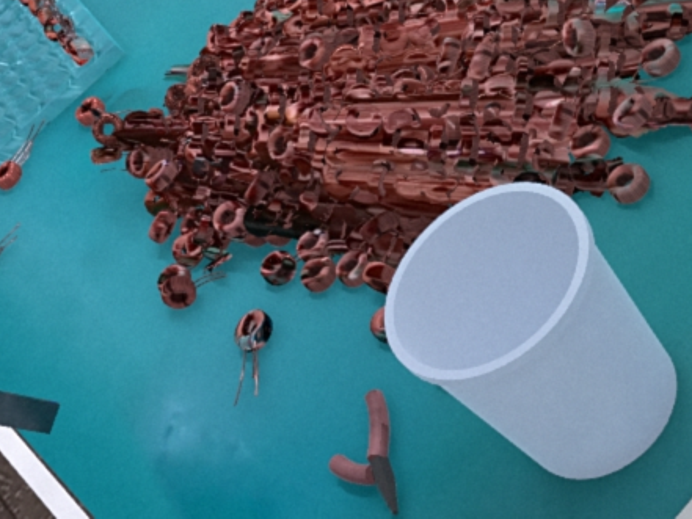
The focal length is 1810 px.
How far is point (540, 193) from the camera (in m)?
1.014
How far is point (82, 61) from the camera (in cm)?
167.0
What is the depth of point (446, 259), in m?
1.057
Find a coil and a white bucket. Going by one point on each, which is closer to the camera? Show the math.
Coil: pixel (262, 328), depth ≈ 128.0 cm
White bucket: pixel (509, 298), depth ≈ 108.1 cm
Depths: 108.1 < 128.0
Closer: white bucket
